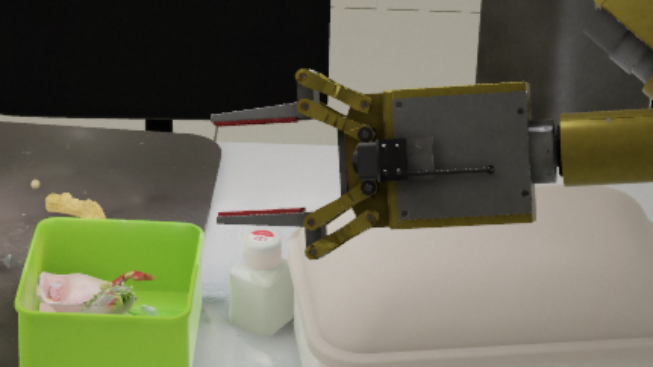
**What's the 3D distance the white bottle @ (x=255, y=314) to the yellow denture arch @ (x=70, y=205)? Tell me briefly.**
Roughly 24 centimetres in a straight line.

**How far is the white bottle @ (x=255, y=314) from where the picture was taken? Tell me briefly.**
Looks like 171 centimetres.

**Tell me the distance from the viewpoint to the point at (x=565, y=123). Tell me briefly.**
Somewhere near 142 centimetres.

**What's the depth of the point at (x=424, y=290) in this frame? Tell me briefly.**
Its depth is about 156 centimetres.

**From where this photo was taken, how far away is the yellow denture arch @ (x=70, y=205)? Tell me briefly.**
Depth: 186 centimetres.

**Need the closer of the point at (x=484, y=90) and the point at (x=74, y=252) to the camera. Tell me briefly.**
Should be the point at (x=484, y=90).

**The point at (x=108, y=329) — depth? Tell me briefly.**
162 centimetres, roughly.

